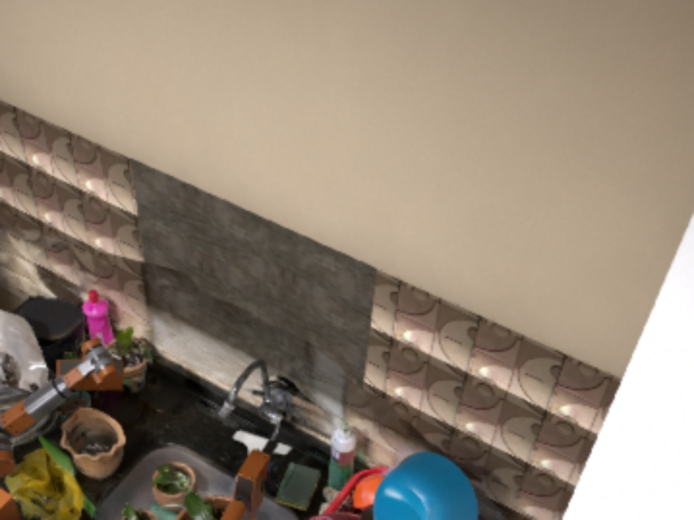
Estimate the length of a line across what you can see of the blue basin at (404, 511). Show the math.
Real size ~ 21.7 cm
Endpoints: (373, 505), (477, 505)
Size in the image = 477 - 373 = 104 px
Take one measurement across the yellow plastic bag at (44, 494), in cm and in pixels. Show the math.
Real size ~ 14.3 cm
Endpoints: (25, 514), (67, 471)
Size in the image = sqrt((67 - 25)**2 + (514 - 471)**2) = 60 px
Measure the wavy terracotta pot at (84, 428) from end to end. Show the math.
Real size ~ 17.7 cm
Endpoints: (75, 413), (115, 471)
Size in the image = sqrt((115 - 75)**2 + (471 - 413)**2) = 70 px
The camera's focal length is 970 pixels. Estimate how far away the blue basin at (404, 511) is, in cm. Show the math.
Distance from the camera = focal length * real size / size in the image = 970 * 21.7 / 104 = 202.4 cm
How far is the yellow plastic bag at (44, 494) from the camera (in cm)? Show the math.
Distance from the camera = focal length * real size / size in the image = 970 * 14.3 / 60 = 231.2 cm
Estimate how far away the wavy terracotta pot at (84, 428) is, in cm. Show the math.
Distance from the camera = focal length * real size / size in the image = 970 * 17.7 / 70 = 245.3 cm
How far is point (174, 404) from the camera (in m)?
2.617
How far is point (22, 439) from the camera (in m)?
2.490
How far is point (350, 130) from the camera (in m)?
1.759
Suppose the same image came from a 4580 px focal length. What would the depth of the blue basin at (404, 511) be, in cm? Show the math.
Distance from the camera = focal length * real size / size in the image = 4580 * 21.7 / 104 = 955.6 cm
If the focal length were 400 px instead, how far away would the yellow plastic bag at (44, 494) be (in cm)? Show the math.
Distance from the camera = focal length * real size / size in the image = 400 * 14.3 / 60 = 95.3 cm
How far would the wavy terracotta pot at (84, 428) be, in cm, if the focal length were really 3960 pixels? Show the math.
Distance from the camera = focal length * real size / size in the image = 3960 * 17.7 / 70 = 1001.3 cm
